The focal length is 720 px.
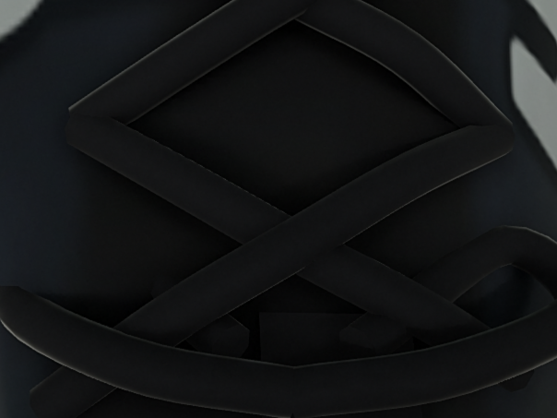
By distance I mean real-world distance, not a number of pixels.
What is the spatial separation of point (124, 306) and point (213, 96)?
0.057ft

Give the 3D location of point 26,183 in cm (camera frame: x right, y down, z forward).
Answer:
(-1.8, -0.2, 5.3)

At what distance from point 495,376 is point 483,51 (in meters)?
0.030

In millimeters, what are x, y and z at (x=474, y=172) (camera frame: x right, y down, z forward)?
(15, -3, 56)

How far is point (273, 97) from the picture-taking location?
0.181 ft

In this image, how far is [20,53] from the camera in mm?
57

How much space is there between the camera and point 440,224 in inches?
2.08

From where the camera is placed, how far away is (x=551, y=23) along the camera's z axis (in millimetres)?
69

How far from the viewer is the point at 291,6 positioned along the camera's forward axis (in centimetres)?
5.3

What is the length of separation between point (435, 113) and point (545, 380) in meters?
0.023

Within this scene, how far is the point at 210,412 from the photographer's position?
4.7 cm

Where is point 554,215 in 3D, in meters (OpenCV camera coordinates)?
(0.024, 0.001, 0.062)

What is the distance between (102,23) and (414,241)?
0.099ft

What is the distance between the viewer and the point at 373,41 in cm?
5.3

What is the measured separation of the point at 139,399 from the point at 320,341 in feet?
0.041

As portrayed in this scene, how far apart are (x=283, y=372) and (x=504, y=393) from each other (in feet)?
0.060

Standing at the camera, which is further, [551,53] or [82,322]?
[551,53]

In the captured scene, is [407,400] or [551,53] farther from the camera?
[551,53]

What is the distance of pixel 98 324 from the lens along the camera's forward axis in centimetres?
4.6

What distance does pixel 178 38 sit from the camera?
53 mm
